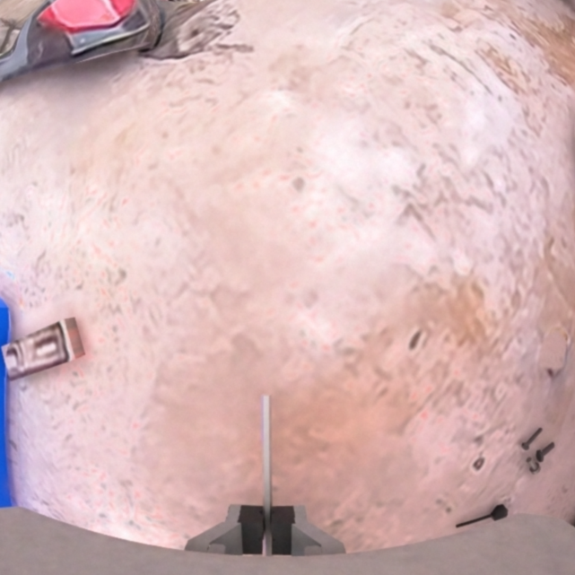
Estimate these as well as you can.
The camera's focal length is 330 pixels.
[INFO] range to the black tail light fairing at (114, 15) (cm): 18.6
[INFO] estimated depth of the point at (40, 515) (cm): 7.3
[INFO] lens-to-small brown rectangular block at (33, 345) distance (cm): 16.5
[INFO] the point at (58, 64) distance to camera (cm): 19.1
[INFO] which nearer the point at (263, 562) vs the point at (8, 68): point at (263, 562)
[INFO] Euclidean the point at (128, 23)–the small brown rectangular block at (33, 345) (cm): 26.4
